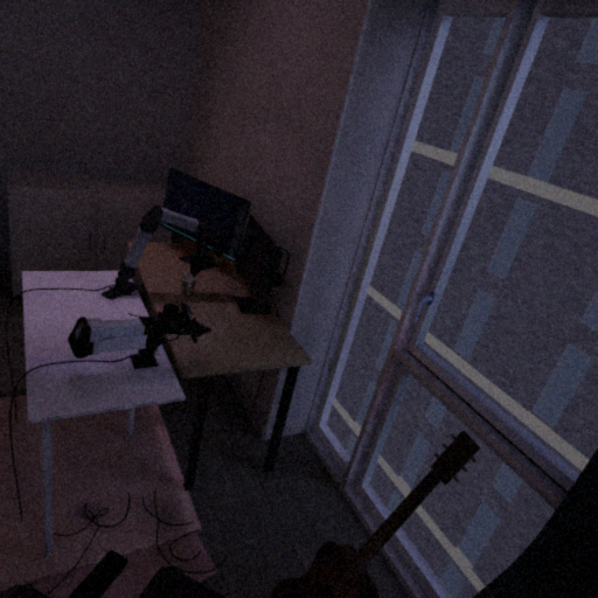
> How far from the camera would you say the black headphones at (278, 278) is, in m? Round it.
~2.1 m
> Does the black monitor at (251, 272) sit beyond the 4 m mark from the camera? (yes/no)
no
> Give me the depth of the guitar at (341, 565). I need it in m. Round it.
~1.6 m
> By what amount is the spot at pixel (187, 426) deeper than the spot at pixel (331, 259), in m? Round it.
~0.4 m
